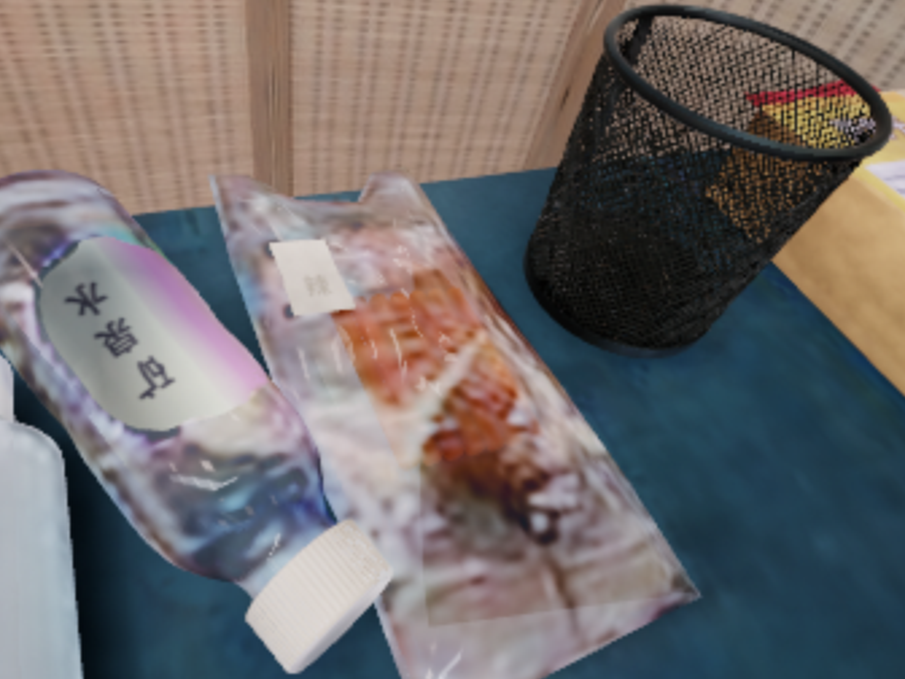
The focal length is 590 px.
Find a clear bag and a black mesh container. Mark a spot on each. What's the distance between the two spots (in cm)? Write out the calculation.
Clear bag: at (391, 357), depth ≈ 18.7 cm
Black mesh container: at (561, 214), depth ≈ 21.8 cm
Offset in the image plane ≈ 8.1 cm
Depth offset = 21.8 - 18.7 = 3.1 cm
Total distance = sqrt(offset in the image plane^2 + depth offset^2) = sqrt(8.1^2 + 3.1^2) = 8.7 cm
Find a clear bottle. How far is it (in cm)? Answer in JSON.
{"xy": [246, 513], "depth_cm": 13.2}
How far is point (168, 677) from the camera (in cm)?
14.5
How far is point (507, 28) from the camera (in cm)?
87.8
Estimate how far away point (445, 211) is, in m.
0.274
